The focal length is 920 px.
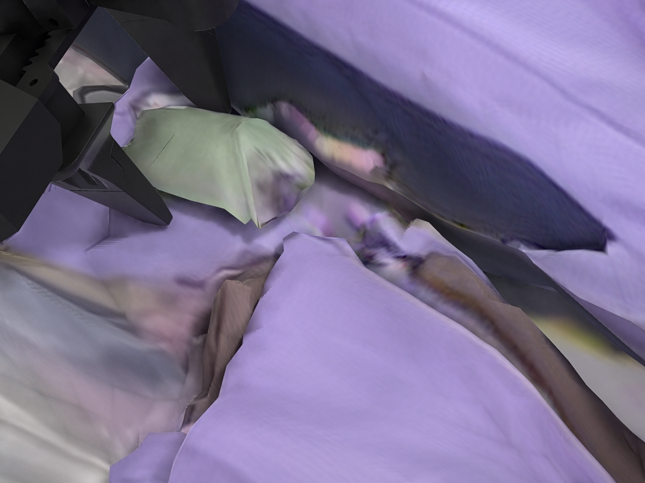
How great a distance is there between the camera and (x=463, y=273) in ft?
1.069

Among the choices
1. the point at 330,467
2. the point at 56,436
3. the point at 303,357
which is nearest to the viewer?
the point at 330,467

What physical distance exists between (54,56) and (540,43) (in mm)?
167

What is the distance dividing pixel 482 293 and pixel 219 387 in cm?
9.8

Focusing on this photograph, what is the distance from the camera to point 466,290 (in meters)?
0.325

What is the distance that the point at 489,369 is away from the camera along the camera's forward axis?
31.3 centimetres

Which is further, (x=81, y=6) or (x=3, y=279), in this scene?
(x=3, y=279)

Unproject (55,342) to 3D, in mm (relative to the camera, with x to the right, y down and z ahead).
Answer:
(-98, 37, 335)

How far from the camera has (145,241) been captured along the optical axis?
0.348 m

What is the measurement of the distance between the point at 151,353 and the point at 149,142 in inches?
3.22

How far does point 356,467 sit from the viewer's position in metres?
0.266

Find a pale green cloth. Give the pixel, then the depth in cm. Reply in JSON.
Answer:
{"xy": [253, 183], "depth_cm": 34.4}

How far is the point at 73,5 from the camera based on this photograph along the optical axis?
26.8 cm

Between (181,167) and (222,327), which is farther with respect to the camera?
(181,167)

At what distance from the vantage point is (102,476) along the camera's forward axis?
1.088ft

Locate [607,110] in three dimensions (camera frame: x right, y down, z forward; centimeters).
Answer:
(9.7, -4.5, 31.2)

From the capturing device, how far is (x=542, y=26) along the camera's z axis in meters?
0.333

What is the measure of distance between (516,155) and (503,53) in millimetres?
37
